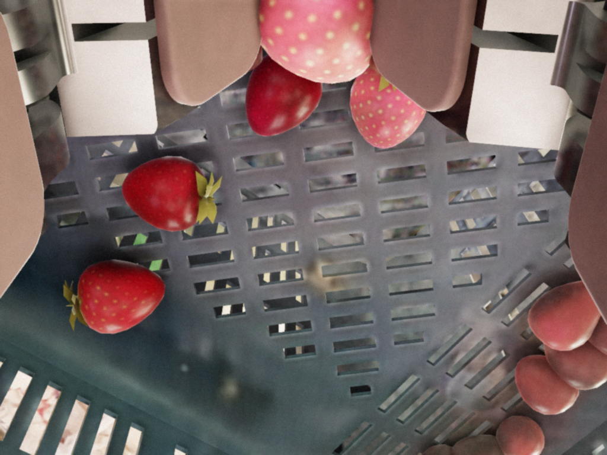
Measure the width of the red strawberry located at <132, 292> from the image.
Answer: The width of the red strawberry located at <132, 292> is 41 mm.
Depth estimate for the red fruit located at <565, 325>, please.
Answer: In this image, the depth of the red fruit located at <565, 325> is roughly 297 mm.
